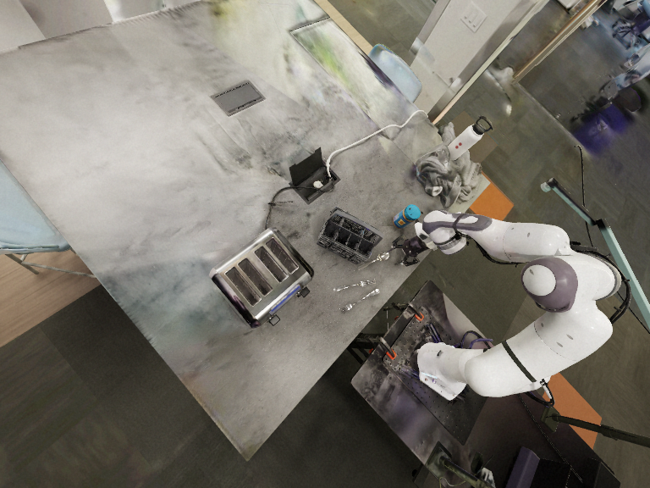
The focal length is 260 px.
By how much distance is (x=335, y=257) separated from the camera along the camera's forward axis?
1.144 meters

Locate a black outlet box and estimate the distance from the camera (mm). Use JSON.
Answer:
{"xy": [301, 173], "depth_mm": 1204}

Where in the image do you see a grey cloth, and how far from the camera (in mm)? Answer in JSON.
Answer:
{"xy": [446, 178], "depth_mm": 1371}

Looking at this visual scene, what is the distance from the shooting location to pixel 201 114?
3.889ft

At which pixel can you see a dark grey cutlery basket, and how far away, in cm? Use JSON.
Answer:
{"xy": [363, 246], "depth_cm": 113.3}

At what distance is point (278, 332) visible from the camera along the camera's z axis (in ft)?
3.229

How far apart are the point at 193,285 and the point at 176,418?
1.174 metres

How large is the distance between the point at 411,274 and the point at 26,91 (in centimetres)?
251.2

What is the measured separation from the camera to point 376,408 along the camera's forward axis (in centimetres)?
98.8

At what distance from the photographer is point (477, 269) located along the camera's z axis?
2.560m

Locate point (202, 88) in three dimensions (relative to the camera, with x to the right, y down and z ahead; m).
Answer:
(-0.581, -0.737, 1.231)

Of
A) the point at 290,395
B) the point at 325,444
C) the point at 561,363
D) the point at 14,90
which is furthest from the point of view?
the point at 325,444

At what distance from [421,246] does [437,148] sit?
2.274 ft

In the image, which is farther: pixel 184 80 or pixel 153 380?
pixel 153 380

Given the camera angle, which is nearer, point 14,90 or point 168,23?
point 14,90

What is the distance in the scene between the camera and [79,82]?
3.538ft

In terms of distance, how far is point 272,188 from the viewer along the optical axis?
1166mm

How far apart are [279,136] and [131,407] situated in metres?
1.776

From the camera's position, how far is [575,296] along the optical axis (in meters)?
0.546

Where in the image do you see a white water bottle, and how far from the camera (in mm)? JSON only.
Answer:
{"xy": [465, 143], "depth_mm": 1394}

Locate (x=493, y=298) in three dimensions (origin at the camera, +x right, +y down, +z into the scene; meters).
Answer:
(1.620, 0.526, 2.501)
